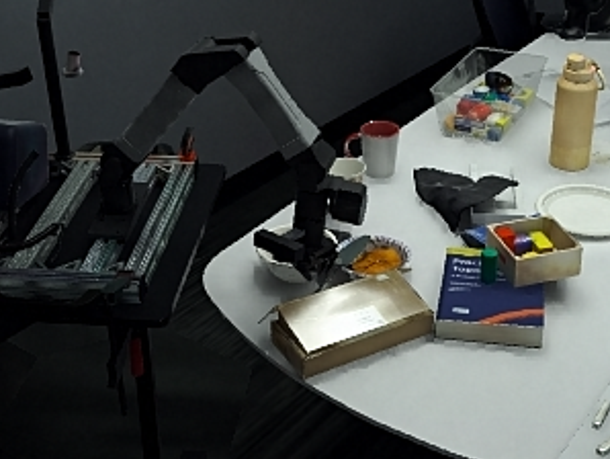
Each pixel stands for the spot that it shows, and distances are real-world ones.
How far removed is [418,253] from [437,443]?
21.77 inches

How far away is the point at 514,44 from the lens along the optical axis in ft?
11.36

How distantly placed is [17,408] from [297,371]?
1387 mm

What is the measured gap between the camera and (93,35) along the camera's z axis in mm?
3105

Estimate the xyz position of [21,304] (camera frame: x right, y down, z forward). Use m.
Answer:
(-0.463, 0.122, 1.743)

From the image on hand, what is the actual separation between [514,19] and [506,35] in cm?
8.6

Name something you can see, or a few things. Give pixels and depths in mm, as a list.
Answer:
- brown cardboard box (320,341): 1768 mm
- blue book (516,308): 1855 mm
- whiteplate (596,212): 2224 mm
- small wooden box (553,232): 2007 mm

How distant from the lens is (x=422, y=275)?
6.675 ft

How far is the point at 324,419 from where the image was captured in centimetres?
283.7

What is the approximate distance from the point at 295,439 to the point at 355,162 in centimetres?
89.0

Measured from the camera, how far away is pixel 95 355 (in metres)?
3.11

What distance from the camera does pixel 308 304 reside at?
1.83 metres

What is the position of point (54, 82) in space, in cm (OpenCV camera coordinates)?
(-49.8, -29.1, 211.2)

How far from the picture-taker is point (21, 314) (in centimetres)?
175.2

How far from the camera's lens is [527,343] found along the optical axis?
5.992 ft
